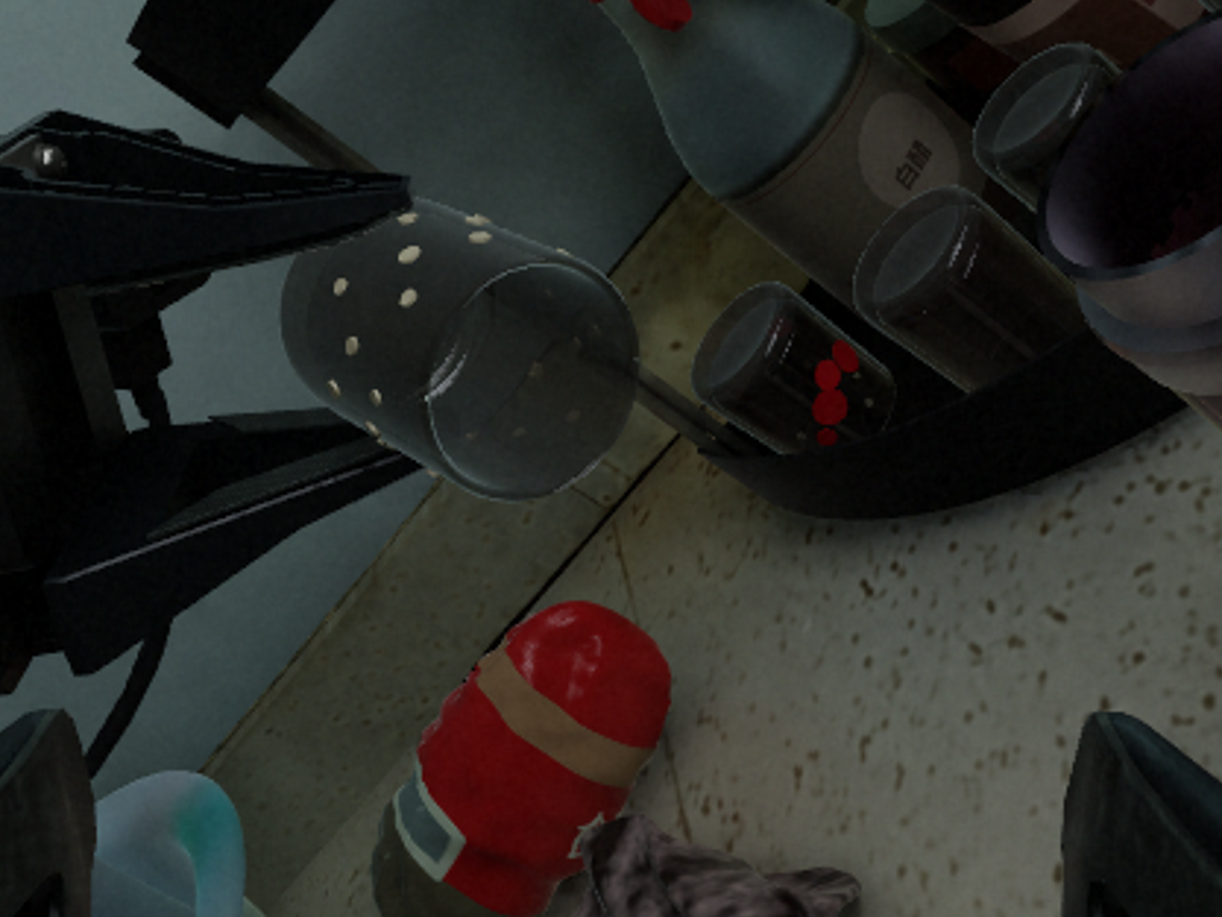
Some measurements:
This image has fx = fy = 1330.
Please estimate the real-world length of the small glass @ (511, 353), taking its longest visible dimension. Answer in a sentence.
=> I'd guess 7.1 cm.
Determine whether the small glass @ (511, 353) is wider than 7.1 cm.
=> No.
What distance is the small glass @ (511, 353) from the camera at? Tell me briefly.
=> About 26.8 cm.
